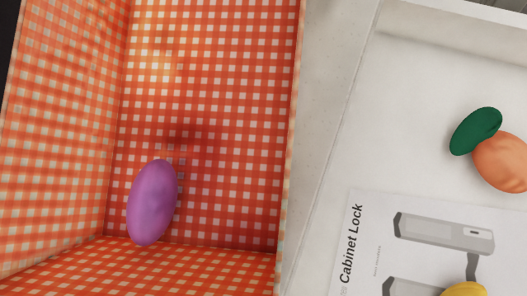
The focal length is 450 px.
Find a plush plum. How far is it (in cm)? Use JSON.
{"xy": [147, 190], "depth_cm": 29.7}
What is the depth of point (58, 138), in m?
0.304
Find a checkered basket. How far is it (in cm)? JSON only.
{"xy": [195, 4], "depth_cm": 36.1}
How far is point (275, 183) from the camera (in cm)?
33.1
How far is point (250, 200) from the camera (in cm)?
33.3
